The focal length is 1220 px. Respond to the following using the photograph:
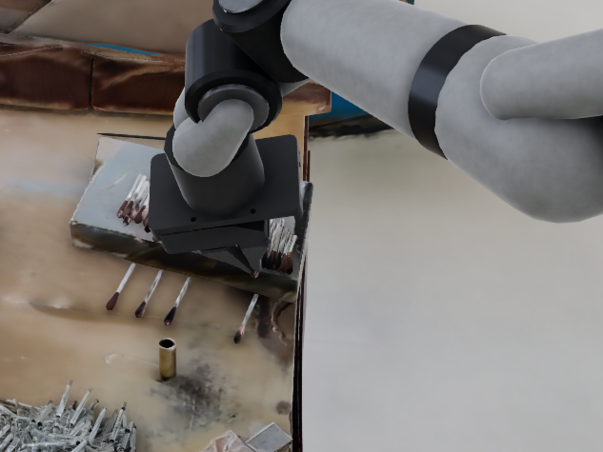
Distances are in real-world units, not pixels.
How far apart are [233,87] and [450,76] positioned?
7.47 inches

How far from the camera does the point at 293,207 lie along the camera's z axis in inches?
30.99

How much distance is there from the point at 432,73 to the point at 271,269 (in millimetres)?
416

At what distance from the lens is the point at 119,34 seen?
115.2cm

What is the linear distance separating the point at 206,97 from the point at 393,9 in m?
0.150

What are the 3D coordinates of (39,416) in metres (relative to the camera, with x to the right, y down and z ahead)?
(-0.179, 0.130, 0.826)

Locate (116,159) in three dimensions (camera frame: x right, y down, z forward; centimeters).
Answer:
(-16.0, -5.8, 105.0)

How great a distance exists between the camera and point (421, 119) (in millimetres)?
556

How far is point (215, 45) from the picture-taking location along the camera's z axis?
707mm

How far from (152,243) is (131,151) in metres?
0.127

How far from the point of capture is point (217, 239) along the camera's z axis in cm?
81.0

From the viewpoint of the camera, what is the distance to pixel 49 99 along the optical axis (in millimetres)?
1137

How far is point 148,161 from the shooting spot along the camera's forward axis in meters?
1.049

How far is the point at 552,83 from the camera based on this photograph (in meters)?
0.480
